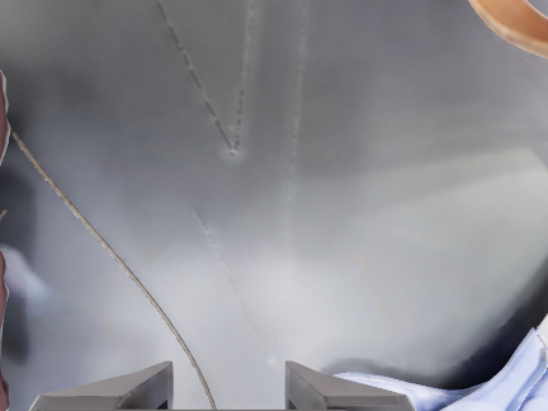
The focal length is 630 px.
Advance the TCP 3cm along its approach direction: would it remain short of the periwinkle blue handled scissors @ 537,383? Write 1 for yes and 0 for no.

1

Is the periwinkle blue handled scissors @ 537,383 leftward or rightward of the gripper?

right

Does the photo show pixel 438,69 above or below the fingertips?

above

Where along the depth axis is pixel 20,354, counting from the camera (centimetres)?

around 28.3cm

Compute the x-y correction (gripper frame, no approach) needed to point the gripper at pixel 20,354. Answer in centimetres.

left by 9.6cm / down by 2.8cm

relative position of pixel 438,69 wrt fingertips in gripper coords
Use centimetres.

right by 9.0cm / up by 10.1cm / forward by 8.1cm

